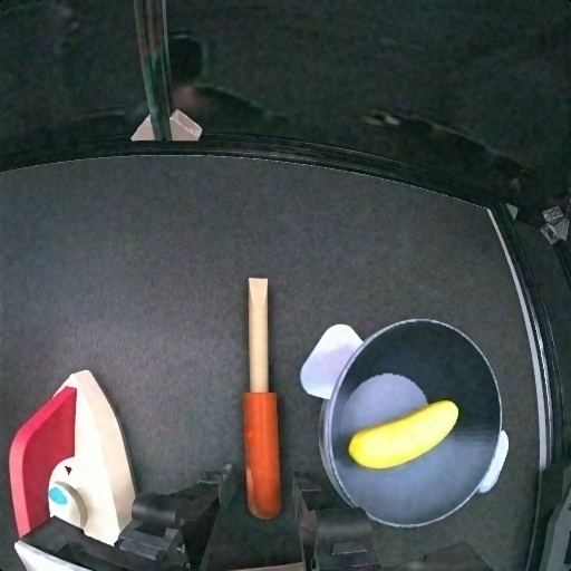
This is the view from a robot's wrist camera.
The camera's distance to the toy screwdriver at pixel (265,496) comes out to 12 cm.
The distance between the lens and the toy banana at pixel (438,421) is 14 cm.
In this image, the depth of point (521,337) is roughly 22 cm.
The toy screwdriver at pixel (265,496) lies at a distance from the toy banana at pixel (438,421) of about 11 cm.
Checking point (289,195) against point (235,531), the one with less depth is point (235,531).
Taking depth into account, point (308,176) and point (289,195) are 4 cm apart.
